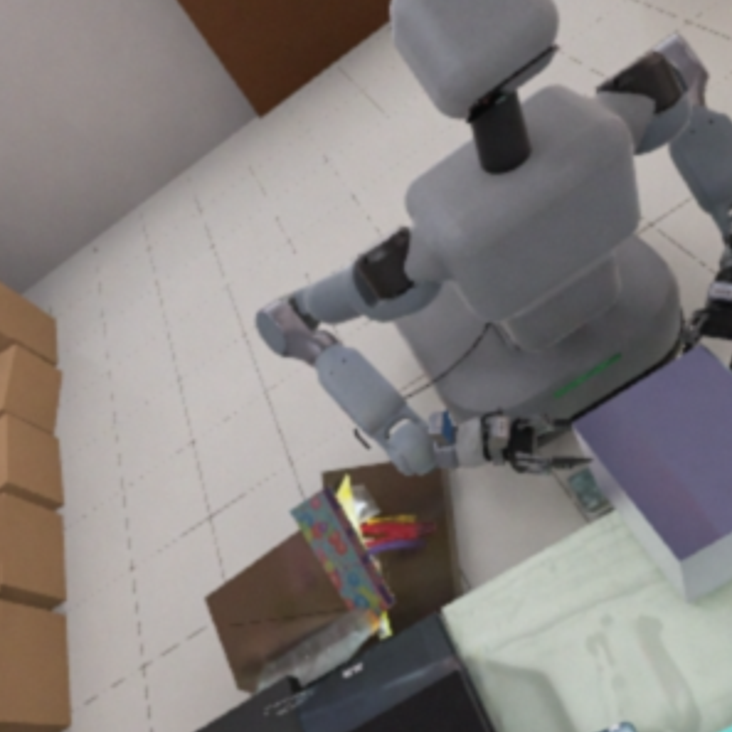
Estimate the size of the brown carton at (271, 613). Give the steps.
Actual size ~ 29.2 cm
Edge pixels: (223, 648), (327, 573)
Size in pixels = sqrt((327 - 223)**2 + (648 - 573)**2) = 128 px
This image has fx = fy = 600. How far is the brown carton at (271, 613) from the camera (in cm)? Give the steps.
Depth = focal length * actual size / size in pixels = 600 * 29.2 / 128 = 136.9 cm
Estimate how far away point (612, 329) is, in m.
1.225
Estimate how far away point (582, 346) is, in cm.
123.4
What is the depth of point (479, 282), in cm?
86.4
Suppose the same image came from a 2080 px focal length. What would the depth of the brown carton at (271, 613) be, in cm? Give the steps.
Depth = focal length * actual size / size in pixels = 2080 * 29.2 / 128 = 474.5 cm
